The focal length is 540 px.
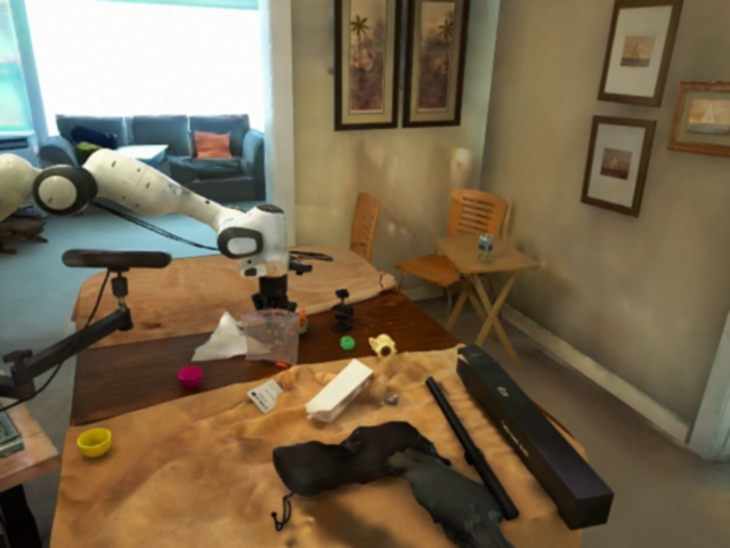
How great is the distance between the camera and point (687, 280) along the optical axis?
2.252 m

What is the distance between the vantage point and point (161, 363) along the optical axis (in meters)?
1.409

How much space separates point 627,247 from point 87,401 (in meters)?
2.283

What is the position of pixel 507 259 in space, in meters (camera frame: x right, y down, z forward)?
(0.684, -0.069, 2.611)

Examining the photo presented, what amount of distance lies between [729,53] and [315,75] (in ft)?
6.061

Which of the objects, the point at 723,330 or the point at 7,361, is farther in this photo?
the point at 723,330

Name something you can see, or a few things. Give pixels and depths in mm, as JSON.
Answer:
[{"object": "dark gray pouch", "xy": [445, 485], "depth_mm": 954}, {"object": "flat white rectangle", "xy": [260, 396], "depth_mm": 1236}, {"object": "clear plastic bag", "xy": [273, 343], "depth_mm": 1372}, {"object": "black pouch", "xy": [321, 472], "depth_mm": 982}, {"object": "cream bunny toy", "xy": [383, 345], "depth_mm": 1429}, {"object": "black rod", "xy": [472, 458], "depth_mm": 1080}]

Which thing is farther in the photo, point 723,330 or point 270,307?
point 723,330

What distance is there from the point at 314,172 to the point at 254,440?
216.3cm

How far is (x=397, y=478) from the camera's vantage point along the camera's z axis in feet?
3.405

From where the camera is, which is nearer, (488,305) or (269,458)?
(269,458)

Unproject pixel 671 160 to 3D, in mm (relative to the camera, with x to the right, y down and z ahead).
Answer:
(1274, -472, 2255)

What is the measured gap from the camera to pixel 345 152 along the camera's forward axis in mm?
3096

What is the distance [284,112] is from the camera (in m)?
2.864

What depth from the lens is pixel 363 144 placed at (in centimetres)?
312.2

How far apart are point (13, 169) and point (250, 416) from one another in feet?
2.349

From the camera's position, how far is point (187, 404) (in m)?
1.233

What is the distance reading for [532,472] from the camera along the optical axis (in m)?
1.056
